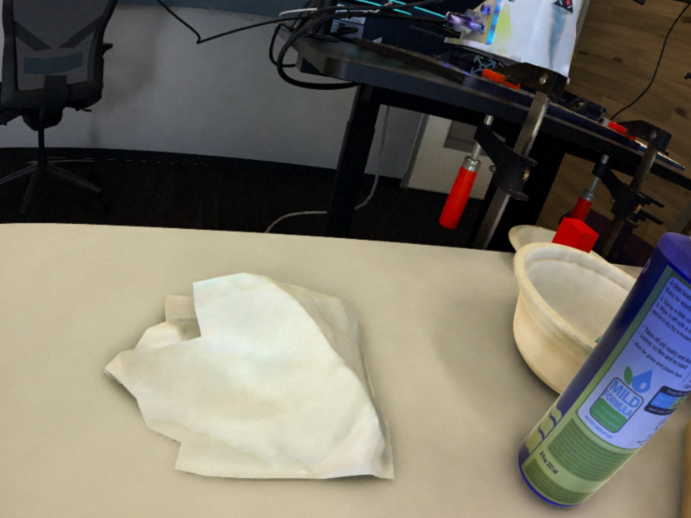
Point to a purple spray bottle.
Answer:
(574, 449)

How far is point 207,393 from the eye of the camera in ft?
0.621

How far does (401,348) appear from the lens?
25.8 centimetres

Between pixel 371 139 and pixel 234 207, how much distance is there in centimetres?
98.2

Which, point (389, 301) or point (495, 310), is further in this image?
point (495, 310)

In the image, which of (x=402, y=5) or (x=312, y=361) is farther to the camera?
(x=402, y=5)

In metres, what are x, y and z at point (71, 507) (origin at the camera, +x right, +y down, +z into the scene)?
(-0.111, 0.097, 0.124)

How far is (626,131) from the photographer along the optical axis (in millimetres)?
448

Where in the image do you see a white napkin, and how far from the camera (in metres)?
(274, 401), 0.191 metres

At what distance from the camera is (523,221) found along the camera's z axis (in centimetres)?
54.6

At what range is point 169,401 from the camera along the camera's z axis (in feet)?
0.592

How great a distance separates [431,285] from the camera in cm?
33.1

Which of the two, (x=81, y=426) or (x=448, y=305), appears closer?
(x=81, y=426)

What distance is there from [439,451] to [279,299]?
0.373ft

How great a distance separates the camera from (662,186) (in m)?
1.851

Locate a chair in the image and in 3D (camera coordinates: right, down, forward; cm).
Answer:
[43,44], at (-114.3, -81.7, 118.1)

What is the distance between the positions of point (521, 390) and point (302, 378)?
5.67 inches

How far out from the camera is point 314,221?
2084 mm

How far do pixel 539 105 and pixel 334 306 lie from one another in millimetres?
278

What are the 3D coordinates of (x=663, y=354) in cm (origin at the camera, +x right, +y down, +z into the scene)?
(11.7, 3.4, 12.3)
